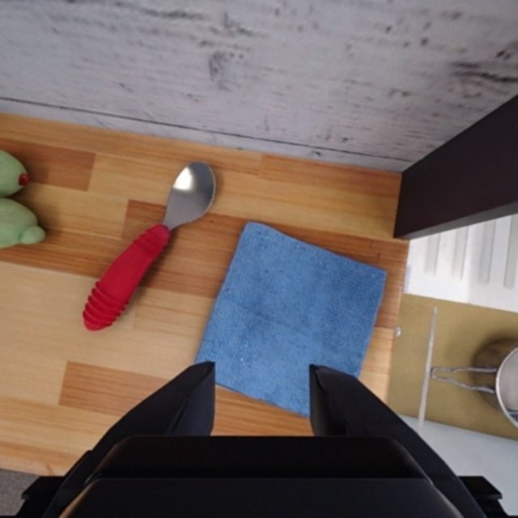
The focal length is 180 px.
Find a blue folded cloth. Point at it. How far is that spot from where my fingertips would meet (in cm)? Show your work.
Where the fingertips would meet: pixel (261, 386), depth ~ 7.7 cm
Blue folded cloth: pixel (259, 329), depth ~ 11.8 cm
Ahead = object depth - fingertip depth = 11.8 - 7.7 = 4.1 cm
Right of the fingertips ~ -0.1 cm
Down from the fingertips ~ -0.9 cm
Total distance = sqrt(ahead**2 + right**2 + down**2) = sqrt(4.1**2 + (-0.1)**2 + (-0.9)**2) = 4.2 cm
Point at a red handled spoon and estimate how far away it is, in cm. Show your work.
Location: (116, 285)
Edges: (87, 329), (211, 169)
Size in pixels = sqrt((211 - 87)**2 + (329 - 169)**2) = 202 px
Real size ~ 12.9 cm
Depth = focal length * real size / size in pixels = 180 * 12.9 / 202 = 11.5 cm
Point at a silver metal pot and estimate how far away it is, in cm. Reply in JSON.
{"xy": [503, 359], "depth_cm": 18.6}
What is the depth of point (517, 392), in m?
0.210
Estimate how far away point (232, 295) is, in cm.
12.0
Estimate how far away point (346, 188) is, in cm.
12.8
